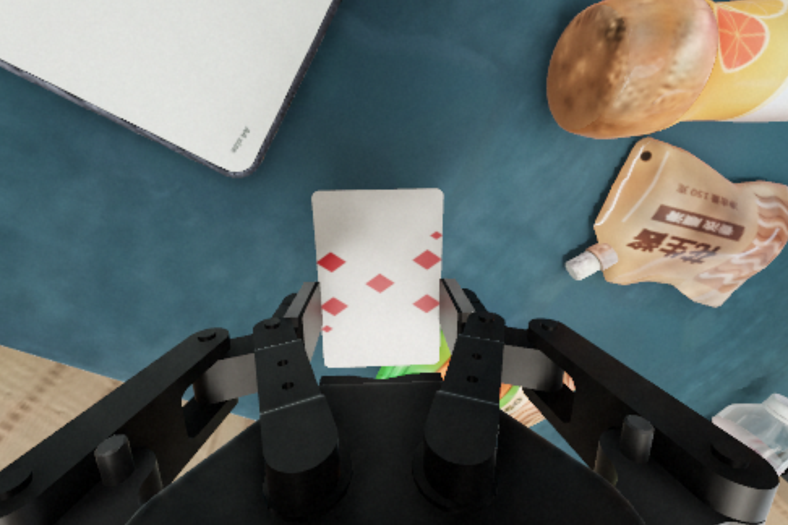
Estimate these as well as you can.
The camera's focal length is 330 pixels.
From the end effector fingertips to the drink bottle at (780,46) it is 0.219 m.
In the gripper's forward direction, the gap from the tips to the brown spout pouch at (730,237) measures 0.089 m.
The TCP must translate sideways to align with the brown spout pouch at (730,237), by 0.259 m to the right.
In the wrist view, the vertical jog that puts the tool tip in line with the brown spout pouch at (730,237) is 0.006 m up.
